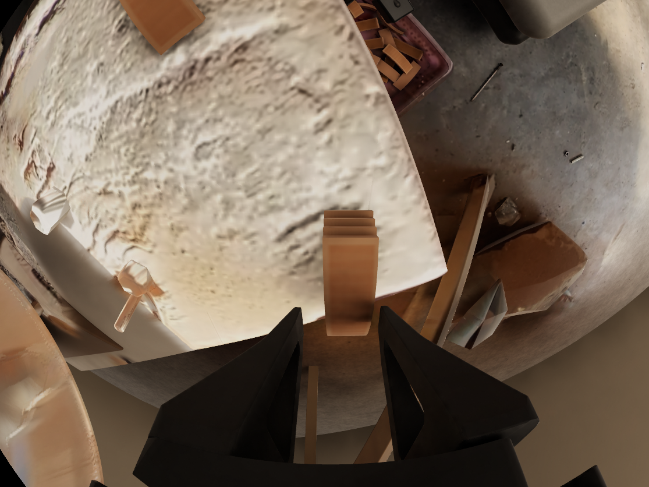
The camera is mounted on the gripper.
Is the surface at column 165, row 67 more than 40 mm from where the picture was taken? yes
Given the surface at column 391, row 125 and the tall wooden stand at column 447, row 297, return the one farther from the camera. The farther one is the tall wooden stand at column 447, row 297.
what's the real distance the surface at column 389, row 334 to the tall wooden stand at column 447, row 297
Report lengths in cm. It comes to 42.7 cm.
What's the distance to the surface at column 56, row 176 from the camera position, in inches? That's 4.3 in.
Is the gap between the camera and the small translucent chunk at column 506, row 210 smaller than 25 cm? no
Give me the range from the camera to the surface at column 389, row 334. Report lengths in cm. 9.2 cm or so.
